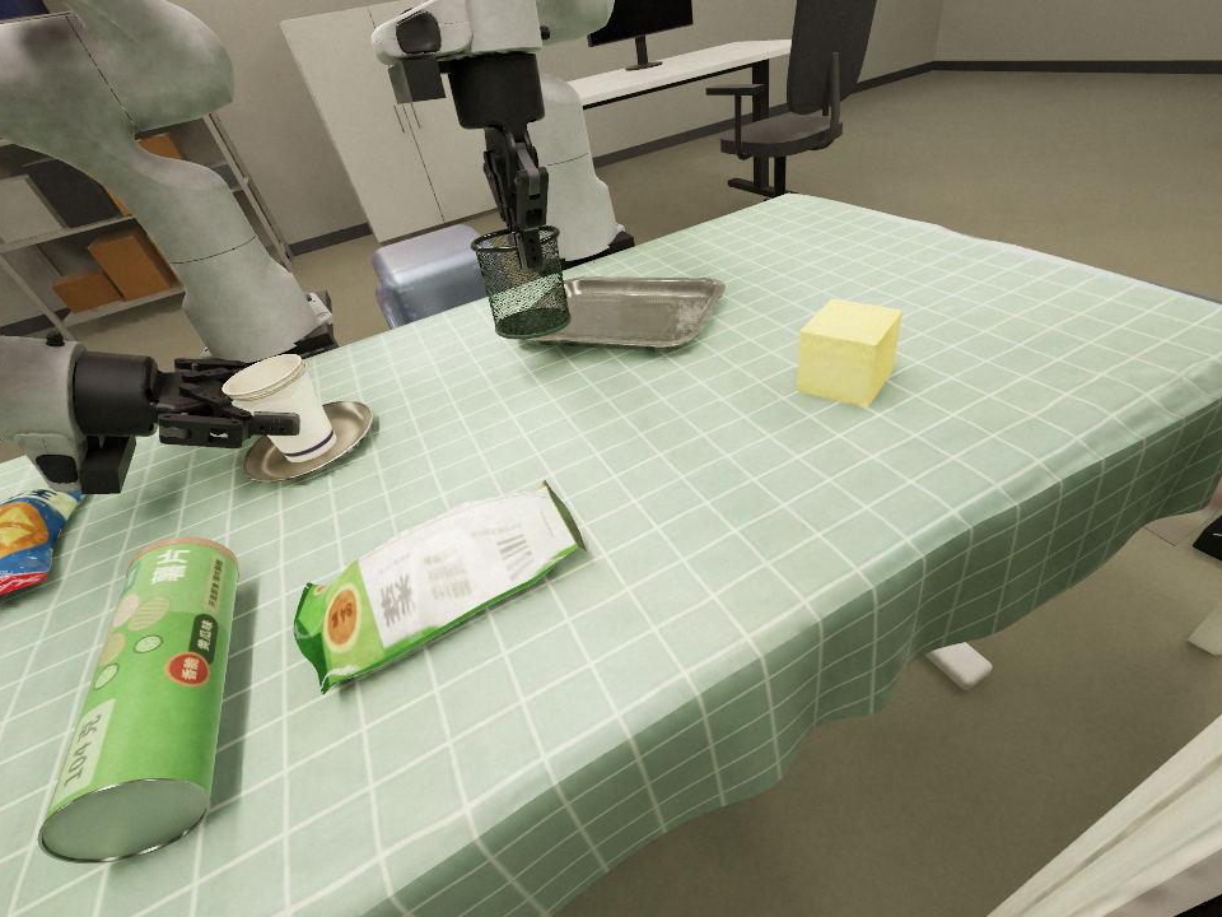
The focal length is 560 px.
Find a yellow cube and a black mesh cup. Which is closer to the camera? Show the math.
Yellow cube: at (854, 339), depth: about 49.3 cm
Black mesh cup: at (530, 327), depth: about 61.3 cm
Comparison: 49.3 < 61.3
Closer to the camera: yellow cube
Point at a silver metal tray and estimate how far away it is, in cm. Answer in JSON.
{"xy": [618, 302], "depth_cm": 78.1}
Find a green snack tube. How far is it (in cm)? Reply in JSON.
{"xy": [129, 744], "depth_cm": 29.7}
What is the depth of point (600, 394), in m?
0.611
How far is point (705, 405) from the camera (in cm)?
56.6
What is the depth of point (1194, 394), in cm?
49.1
